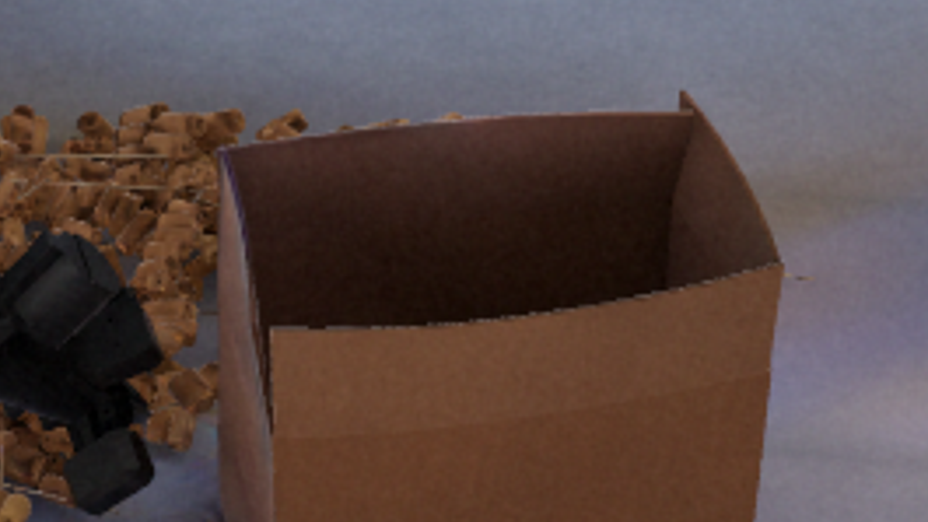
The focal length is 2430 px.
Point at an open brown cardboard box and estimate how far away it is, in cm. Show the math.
Pixel: (558, 425)
Edges: (217, 419), (769, 357)
Size in the image = sqrt((769 - 217)^2 + (419 - 357)^2) = 555 px
Real size ≈ 39.5 cm
Distance from the camera = focal length * real size / size in the image = 2430 * 39.5 / 555 = 172.9 cm
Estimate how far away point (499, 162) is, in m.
1.722
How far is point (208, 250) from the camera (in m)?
2.080
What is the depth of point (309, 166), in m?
1.689
